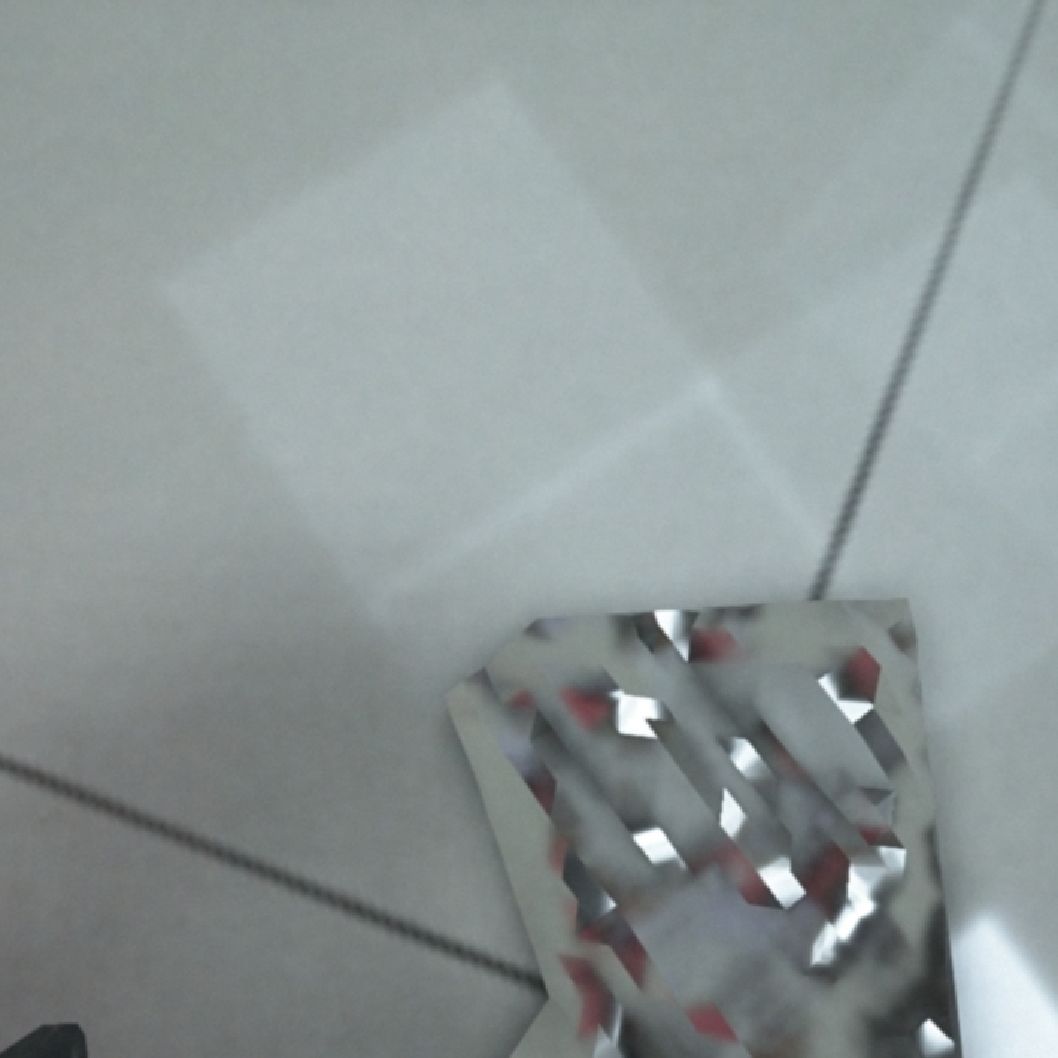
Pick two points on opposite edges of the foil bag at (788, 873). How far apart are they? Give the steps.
True size ≈ 6.0 cm
Edge pixels: (509, 877), (941, 872)
Size in pixels = √((941 - 509)² + (877 - 872)²) = 432 px
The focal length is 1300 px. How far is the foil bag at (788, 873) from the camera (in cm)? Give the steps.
Depth = focal length · true size / size in pixels = 1300 · 6.0 / 432 = 18.1 cm
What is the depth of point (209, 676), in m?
0.19
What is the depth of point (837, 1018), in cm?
16.4
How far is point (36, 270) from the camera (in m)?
0.20
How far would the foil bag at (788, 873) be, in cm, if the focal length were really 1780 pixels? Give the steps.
Depth = focal length · true size / size in pixels = 1780 · 6.0 / 432 = 24.7 cm
